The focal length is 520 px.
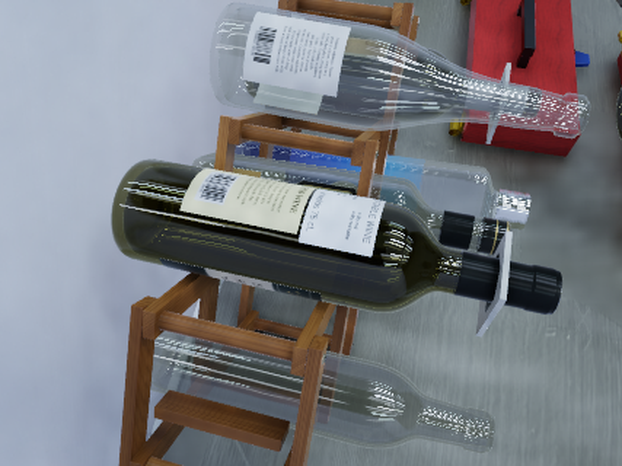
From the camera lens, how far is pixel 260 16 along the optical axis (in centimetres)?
40.4

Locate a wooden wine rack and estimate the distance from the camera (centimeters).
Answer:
[174, 412], 33.7 centimeters

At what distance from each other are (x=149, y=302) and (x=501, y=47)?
1.903 feet

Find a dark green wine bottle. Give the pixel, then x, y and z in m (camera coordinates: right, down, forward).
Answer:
(185, 214), at (-0.080, -0.012, 0.335)

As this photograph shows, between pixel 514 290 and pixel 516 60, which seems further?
pixel 516 60

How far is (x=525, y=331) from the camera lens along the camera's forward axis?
53.7cm

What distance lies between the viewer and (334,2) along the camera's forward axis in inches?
18.22

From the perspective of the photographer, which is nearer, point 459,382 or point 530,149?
point 459,382

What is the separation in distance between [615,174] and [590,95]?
0.132 m

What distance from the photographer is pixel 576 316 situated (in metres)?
0.541

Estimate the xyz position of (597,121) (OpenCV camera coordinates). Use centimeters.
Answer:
(37.6, -14.6, 67.0)

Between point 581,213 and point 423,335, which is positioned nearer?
point 423,335

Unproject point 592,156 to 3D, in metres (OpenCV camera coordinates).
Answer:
(0.353, -0.096, 0.643)

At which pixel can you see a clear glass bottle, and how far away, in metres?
(407, 77), 0.390 metres

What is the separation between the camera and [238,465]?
1.612ft

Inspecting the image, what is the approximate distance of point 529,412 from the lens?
1.628 feet

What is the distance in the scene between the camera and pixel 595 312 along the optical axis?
54.2 cm

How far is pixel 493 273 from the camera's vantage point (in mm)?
321

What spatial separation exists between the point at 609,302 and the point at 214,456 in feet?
1.431

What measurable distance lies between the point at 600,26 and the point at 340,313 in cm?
65.6

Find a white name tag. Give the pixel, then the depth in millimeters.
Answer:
(484, 321), 337 millimeters
